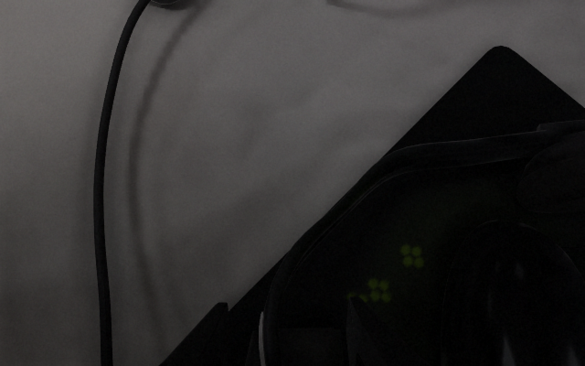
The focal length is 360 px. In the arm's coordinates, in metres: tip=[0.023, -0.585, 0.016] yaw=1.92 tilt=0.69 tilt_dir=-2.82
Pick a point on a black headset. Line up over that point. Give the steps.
Black headset: at (549, 190)
Where the gripper would land: (283, 304)
Error right in the picture ≈ 0.103 m
Error up in the picture ≈ 0.044 m
Picture right, in the arm's axes = (cos(yaw), sin(yaw)) = (cos(1.92), sin(1.92)) = (-0.342, 0.940)
Picture up, in the arm's axes = (-sin(yaw), cos(yaw)) = (-0.940, -0.342)
Move = error right * picture right + error up * picture up = 0.103 * (-0.342, 0.940) + 0.044 * (-0.940, -0.342) = (-0.077, 0.082) m
Goal = tip + move = (0.023, -0.585) + (-0.077, 0.082) = (-0.054, -0.503) m
Length of the move = sqrt((-0.077)^2 + 0.082^2) = 0.112 m
Lined up to begin with (within 0.02 m)? 0.112 >= 0.02, so no
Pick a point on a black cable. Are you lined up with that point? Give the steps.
Black cable: at (101, 262)
Where the gripper would land: (283, 304)
Error right in the picture ≈ -0.071 m
Error up in the picture ≈ 0.017 m
Picture right, in the arm's axes = (cos(yaw), sin(yaw)) = (cos(1.92), sin(1.92)) = (-0.342, 0.940)
Picture up, in the arm's axes = (-sin(yaw), cos(yaw)) = (-0.940, -0.342)
Move = error right * picture right + error up * picture up = -0.071 * (-0.342, 0.940) + 0.017 * (-0.940, -0.342) = (0.008, -0.073) m
Goal = tip + move = (0.023, -0.585) + (0.008, -0.073) = (0.031, -0.658) m
Length of the move = sqrt(0.008^2 + (-0.073)^2) = 0.073 m
Lined up (within 0.02 m)? 0.073 >= 0.02, so no
